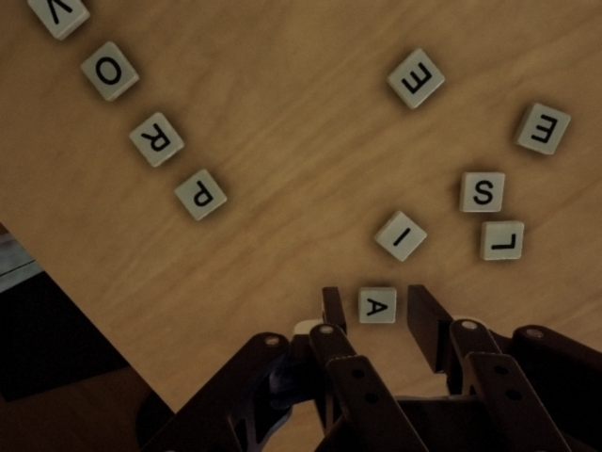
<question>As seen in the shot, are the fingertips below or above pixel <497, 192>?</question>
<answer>below</answer>
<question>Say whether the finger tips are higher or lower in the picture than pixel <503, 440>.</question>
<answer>higher</answer>
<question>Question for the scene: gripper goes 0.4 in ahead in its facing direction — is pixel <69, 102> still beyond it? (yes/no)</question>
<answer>yes</answer>
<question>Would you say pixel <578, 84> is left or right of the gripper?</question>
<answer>right</answer>
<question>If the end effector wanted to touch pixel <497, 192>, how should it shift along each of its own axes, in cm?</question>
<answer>right: 5.9 cm, up: 5.0 cm, forward: 1.4 cm</answer>
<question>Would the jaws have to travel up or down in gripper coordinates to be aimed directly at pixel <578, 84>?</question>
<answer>up</answer>
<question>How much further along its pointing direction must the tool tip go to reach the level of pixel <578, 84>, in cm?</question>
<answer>1.9 cm</answer>
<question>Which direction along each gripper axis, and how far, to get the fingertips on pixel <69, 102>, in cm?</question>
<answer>left: 14.2 cm, up: 9.2 cm, forward: 2.1 cm</answer>
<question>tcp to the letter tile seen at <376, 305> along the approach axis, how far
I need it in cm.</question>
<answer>1.4 cm</answer>
